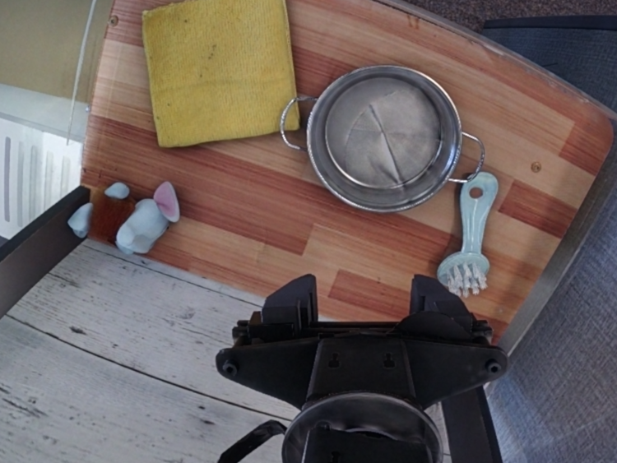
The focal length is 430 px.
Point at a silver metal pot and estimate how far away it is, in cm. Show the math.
Position in the image: (416, 128)
Opposite edges: (315, 171), (454, 105)
Size in pixels = sqrt((454 - 315)^2 + (171 - 105)^2) = 154 px
Actual size: about 9.8 cm
Distance from the camera = focal length * actual size / size in pixels = 430 * 9.8 / 154 = 27.4 cm
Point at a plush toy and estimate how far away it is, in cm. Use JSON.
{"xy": [127, 226], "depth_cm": 28.1}
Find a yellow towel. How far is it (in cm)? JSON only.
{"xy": [191, 64], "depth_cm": 24.7}
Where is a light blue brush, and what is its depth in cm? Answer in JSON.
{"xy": [466, 268], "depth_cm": 30.6}
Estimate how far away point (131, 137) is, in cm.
27.9
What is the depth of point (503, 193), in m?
0.306
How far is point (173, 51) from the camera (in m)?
0.242
